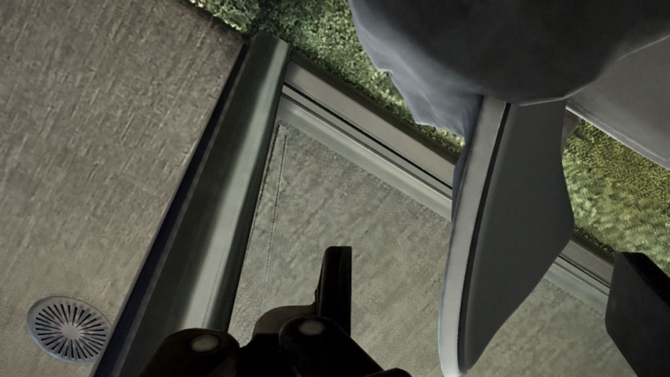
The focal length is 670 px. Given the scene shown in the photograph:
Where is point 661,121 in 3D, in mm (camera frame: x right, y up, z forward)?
(274, 56, 563)

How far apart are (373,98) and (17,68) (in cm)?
72.1

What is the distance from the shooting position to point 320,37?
1305 millimetres

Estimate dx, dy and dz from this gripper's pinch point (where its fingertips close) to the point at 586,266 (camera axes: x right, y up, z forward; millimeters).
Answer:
(519, -151, 1306)

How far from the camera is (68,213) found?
151.8 centimetres

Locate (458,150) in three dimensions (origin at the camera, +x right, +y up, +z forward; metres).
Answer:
(0.262, 0.080, 1.422)

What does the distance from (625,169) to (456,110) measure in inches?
54.19

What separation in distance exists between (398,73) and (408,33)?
9.7 centimetres

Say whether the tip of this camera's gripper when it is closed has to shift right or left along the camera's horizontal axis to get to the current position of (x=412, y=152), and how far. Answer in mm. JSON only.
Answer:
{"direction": "right", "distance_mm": 120}

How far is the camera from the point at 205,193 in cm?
76.2

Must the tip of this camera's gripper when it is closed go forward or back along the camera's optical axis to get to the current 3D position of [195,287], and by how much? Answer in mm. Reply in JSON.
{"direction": "forward", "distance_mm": 457}

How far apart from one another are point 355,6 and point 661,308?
3.78 inches

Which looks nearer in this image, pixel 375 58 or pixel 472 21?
pixel 472 21

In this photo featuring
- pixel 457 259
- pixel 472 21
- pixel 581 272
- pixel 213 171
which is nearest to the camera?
pixel 472 21

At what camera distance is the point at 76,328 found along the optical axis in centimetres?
168.5

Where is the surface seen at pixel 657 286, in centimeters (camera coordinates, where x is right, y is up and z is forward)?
(6.9, -2.1, 14.2)

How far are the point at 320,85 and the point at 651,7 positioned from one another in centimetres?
118.0

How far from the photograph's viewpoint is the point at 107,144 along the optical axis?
142.9 cm

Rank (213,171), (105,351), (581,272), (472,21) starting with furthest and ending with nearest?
(581,272)
(213,171)
(105,351)
(472,21)

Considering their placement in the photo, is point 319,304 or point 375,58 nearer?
point 319,304

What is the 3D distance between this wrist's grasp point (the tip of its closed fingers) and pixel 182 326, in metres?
0.453

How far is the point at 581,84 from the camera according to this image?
12.0 cm

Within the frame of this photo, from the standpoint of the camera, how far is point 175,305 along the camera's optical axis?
599 mm

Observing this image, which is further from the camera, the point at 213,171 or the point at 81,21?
the point at 81,21

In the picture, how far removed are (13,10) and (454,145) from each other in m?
0.917

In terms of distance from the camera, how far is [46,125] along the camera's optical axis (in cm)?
141.0

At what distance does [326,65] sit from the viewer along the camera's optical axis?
1332 mm
